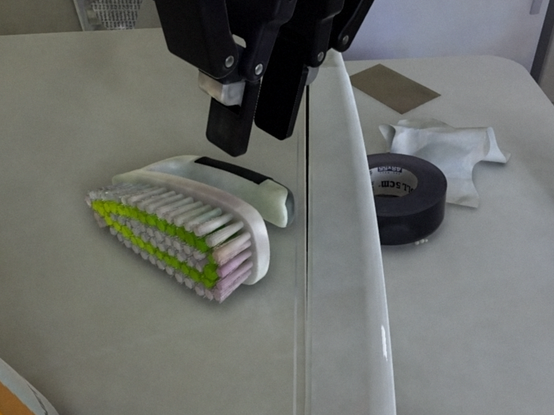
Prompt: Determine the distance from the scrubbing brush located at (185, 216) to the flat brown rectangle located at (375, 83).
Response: 88.2 centimetres

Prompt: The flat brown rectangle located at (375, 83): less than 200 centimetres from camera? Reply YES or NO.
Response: YES

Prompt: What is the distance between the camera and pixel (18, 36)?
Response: 49.3 centimetres

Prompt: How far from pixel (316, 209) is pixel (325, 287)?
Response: 5.4 centimetres

